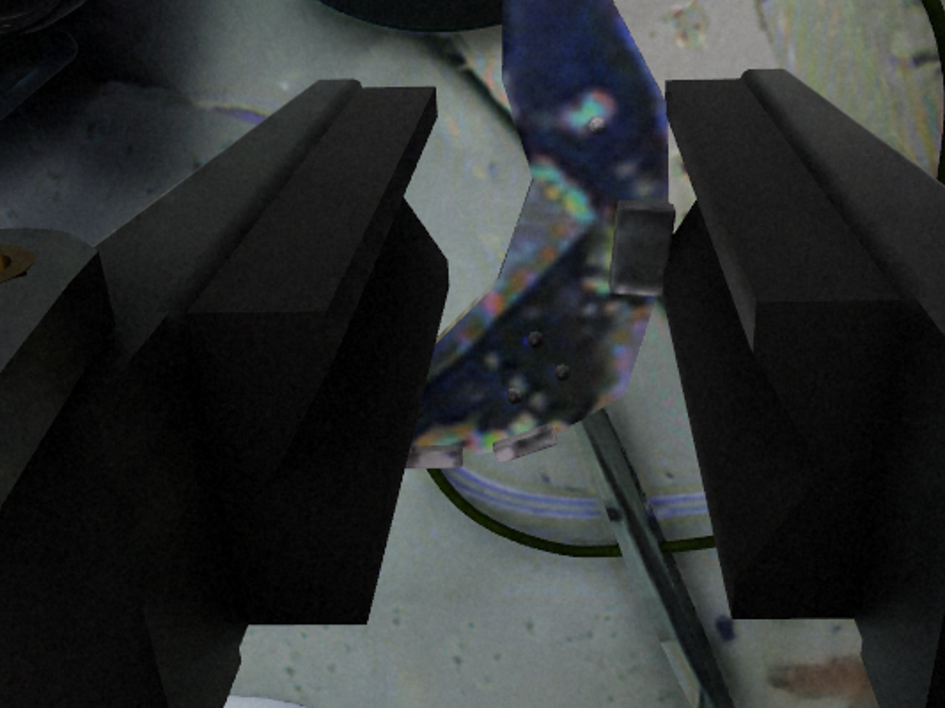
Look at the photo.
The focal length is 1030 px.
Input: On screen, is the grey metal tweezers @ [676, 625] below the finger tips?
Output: Yes.
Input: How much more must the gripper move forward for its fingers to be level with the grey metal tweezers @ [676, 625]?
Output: 0.077 m.
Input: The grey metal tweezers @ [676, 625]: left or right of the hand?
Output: Right.
